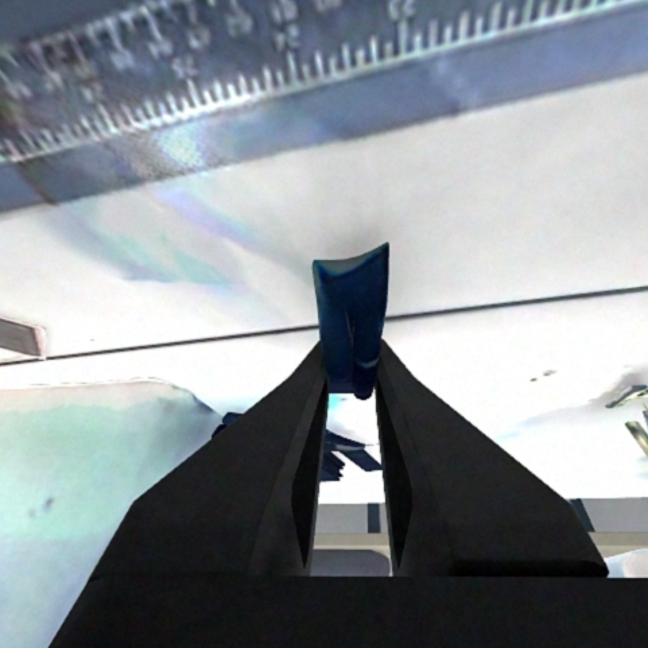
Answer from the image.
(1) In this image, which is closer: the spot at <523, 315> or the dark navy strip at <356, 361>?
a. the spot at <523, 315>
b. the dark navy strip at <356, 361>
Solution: b. the dark navy strip at <356, 361>
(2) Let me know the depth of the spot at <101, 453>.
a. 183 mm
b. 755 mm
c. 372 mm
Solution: a. 183 mm
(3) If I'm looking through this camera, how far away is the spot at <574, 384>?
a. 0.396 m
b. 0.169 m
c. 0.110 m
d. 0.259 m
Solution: b. 0.169 m
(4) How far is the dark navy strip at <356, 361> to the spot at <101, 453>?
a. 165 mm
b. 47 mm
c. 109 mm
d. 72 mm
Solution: a. 165 mm
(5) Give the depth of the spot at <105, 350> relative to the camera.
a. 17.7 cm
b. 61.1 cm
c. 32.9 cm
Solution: a. 17.7 cm
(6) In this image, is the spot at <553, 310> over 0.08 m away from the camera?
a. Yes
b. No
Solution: a. Yes
